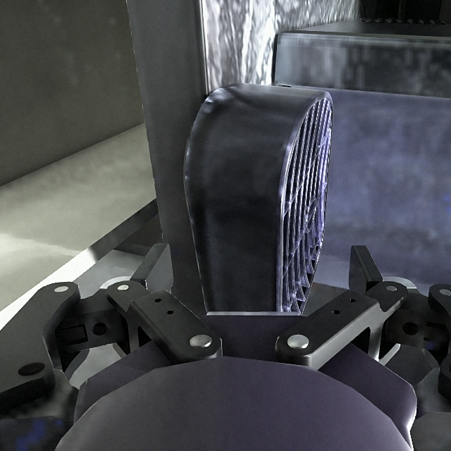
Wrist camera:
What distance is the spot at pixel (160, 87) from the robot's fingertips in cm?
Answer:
about 9.1 centimeters
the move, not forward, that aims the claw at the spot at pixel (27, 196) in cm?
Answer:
left 16.4 centimeters, up 0.7 centimeters
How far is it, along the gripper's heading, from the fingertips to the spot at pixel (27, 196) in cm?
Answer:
about 7.8 centimeters
